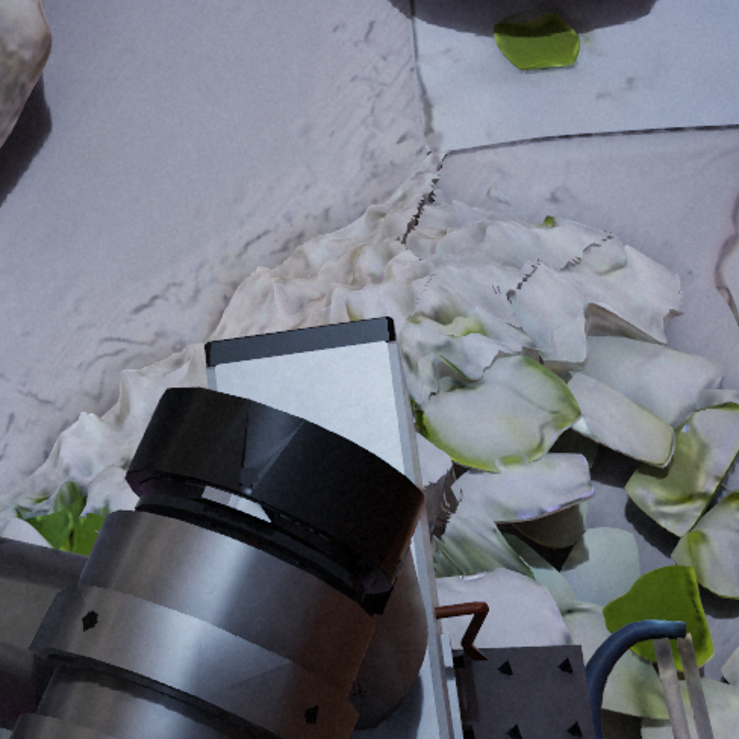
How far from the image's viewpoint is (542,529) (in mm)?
948

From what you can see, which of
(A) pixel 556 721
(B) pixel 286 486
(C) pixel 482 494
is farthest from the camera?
(C) pixel 482 494

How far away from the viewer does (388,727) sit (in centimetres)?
63.5

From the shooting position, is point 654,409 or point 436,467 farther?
point 654,409

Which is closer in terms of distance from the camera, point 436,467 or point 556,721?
point 556,721

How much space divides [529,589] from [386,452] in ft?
0.830

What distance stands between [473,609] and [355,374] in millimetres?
61

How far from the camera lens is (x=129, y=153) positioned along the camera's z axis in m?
1.021

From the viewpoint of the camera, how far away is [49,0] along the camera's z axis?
41.28 inches

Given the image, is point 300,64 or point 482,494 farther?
point 300,64

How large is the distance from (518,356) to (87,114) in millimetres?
191

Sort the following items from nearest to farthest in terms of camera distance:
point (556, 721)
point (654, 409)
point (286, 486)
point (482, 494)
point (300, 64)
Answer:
point (286, 486), point (556, 721), point (482, 494), point (654, 409), point (300, 64)

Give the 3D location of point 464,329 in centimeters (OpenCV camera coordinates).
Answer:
(3.1, -1.3, 94.6)

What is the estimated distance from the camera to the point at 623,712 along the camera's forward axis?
2.991ft

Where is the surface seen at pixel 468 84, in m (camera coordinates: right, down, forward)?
(0.035, -0.101, 1.034)

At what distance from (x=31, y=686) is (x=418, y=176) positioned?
1.722 ft

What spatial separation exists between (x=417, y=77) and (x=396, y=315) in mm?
125

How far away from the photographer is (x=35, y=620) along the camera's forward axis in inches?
20.19

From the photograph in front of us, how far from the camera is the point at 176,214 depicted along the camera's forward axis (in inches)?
39.81

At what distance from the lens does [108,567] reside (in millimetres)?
497

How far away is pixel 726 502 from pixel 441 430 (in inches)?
4.11

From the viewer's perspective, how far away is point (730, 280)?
100.5 centimetres

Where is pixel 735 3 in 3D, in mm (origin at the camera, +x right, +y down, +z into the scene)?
(132, -132, 1051)
